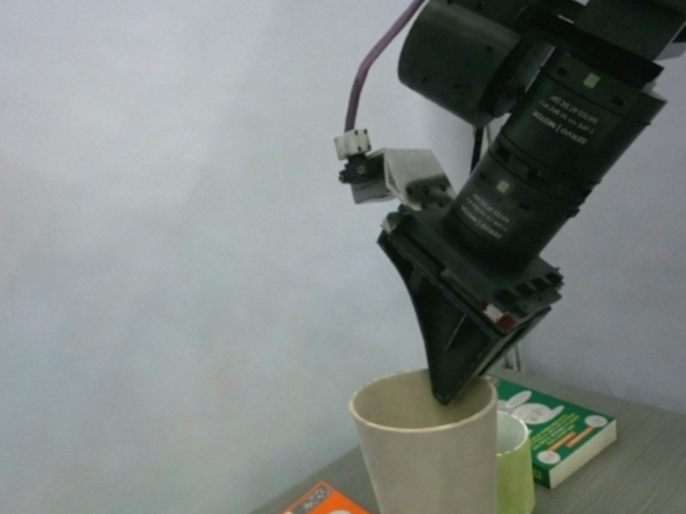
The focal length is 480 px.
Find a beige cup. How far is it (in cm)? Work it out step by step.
Pixel: (405, 442)
Edge pixels: (372, 486), (496, 486)
Apparent span = 496 - 372 = 124 px
Physical span ≈ 7.1 cm
Depth = focal length · physical span / apparent span = 480 · 7.1 / 124 = 27.5 cm
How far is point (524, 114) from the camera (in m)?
0.238
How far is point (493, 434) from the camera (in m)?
0.272
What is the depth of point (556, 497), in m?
0.537
